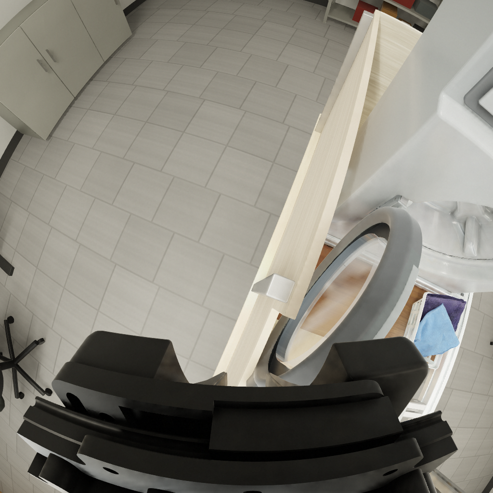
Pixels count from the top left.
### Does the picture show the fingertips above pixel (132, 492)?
Yes.

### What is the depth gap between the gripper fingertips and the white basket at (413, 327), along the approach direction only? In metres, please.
The axial distance from the jaws to the white basket at (413, 327) is 0.234 metres.

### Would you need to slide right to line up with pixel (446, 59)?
Yes

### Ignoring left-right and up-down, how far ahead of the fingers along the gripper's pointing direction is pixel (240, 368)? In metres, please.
Looking down the gripper's axis, the fingertips are behind pixel (240, 368) by 0.133 metres.

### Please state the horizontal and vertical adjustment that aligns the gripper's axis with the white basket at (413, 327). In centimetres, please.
The sideways and vertical offset from the gripper's axis to the white basket at (413, 327) is 33.7 centimetres right and 17.8 centimetres down.

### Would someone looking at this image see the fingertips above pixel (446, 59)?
No.

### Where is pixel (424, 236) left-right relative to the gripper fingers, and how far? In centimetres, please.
The arm's lateral step to align the jaws with pixel (424, 236) is 32.6 centimetres right.

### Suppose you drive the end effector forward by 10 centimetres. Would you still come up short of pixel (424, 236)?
Yes

